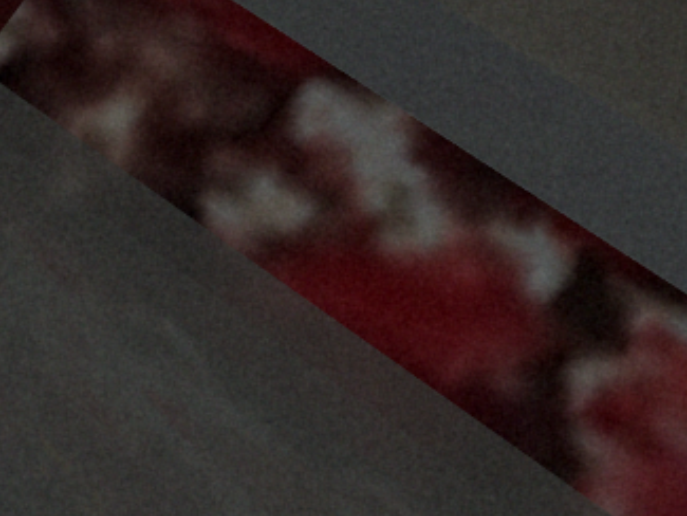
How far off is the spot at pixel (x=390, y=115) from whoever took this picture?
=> 32.4 cm
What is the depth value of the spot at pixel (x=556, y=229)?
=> 31.0 cm
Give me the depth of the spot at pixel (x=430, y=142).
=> 32.1 cm
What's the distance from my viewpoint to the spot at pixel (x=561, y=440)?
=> 30.0 cm
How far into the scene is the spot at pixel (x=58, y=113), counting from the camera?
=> 34.1 cm
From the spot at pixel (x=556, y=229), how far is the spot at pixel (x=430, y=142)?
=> 1.9 cm
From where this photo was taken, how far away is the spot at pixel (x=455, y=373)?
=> 30.8 cm
